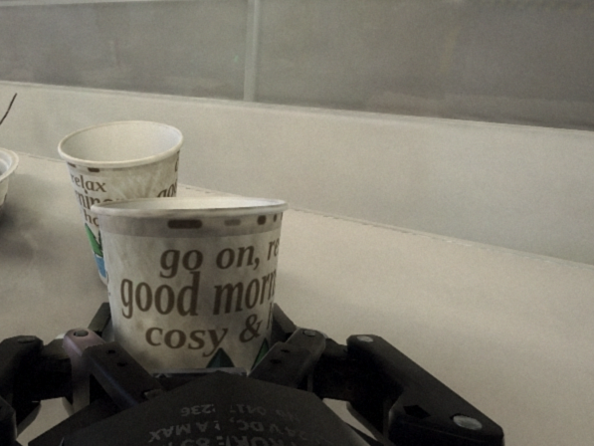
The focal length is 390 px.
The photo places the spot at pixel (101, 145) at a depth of 274 millimetres.
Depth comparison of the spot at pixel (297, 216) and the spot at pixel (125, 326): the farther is the spot at pixel (297, 216).
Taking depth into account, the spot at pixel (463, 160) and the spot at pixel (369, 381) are 272 millimetres apart.
